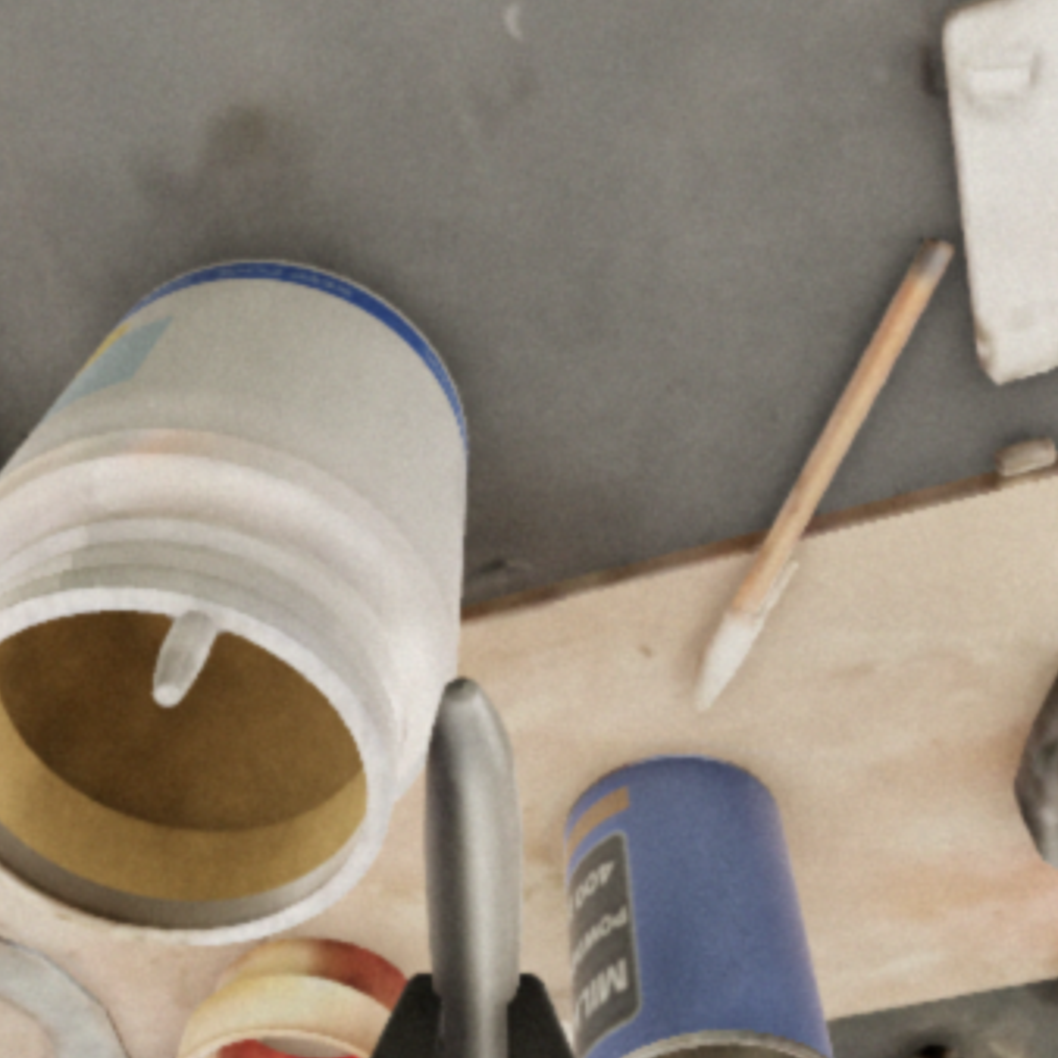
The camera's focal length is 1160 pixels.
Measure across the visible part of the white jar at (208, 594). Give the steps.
Physical size: about 16.1 cm
Edges: (89, 929), (325, 269)
Size in the image = sqrt((325 - 89)^2 + (929 - 269)^2) = 701 px
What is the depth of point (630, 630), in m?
0.359
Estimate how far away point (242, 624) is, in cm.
18.9
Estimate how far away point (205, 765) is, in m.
0.287
